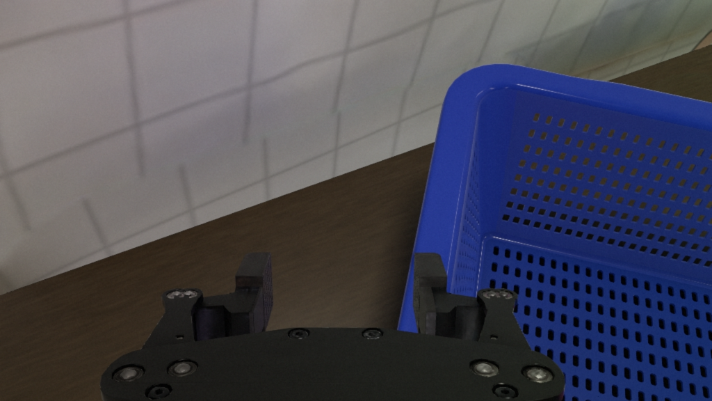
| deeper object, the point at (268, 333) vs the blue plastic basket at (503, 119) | The blue plastic basket at (503, 119) |
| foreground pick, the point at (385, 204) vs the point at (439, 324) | The point at (439, 324) |
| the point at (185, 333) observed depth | 14 cm |
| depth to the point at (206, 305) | 16 cm |
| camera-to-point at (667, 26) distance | 64 cm |
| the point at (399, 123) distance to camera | 51 cm |
